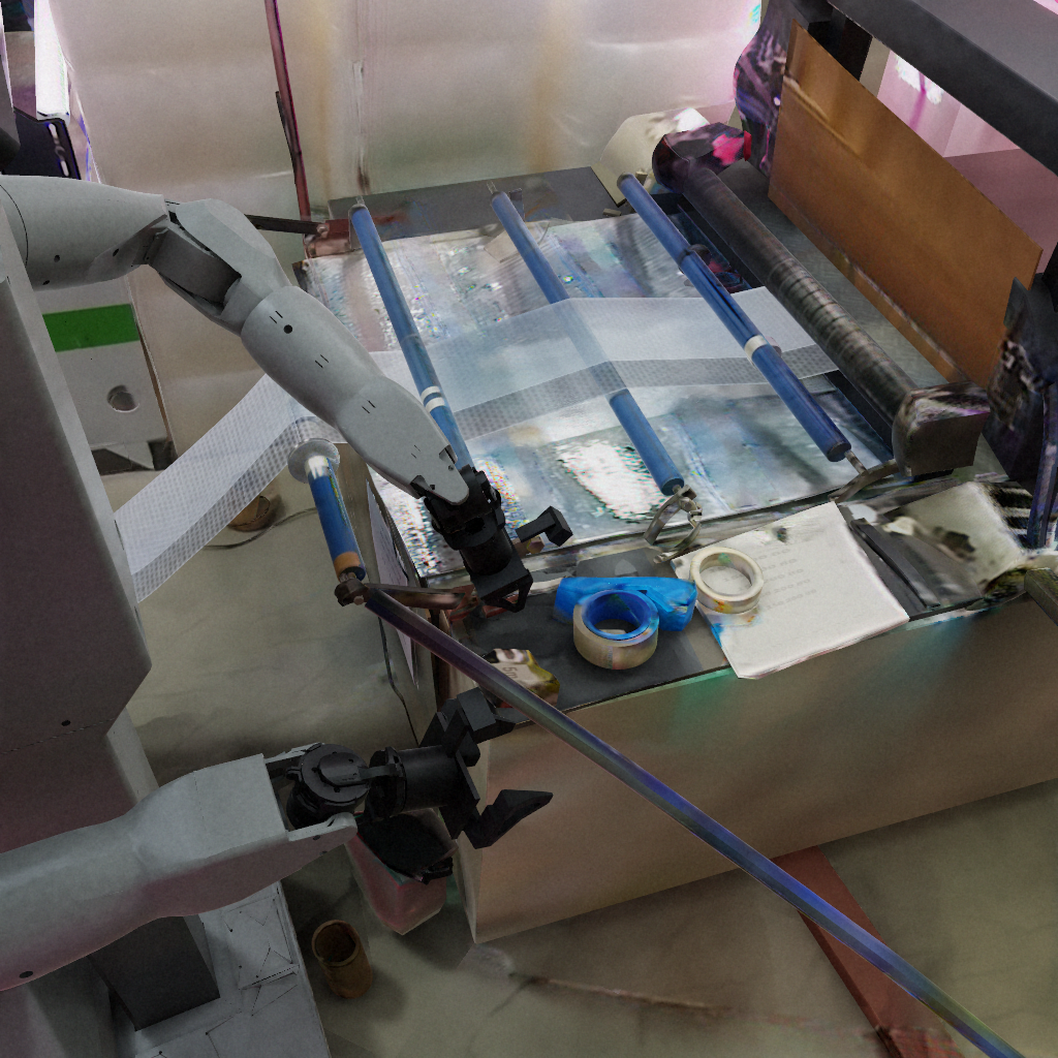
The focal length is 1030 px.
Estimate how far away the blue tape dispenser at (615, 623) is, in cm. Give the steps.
Physical span ≈ 16.8 cm
Opposite edges: (561, 623), (689, 623)
Span in the image = 689 − 561 = 128 px
Depth = focal length × physical span ÷ span in the image = 1030 × 16.8 ÷ 128 = 135.2 cm
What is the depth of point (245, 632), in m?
2.296
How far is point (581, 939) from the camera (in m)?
1.847
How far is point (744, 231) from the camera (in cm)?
186.9
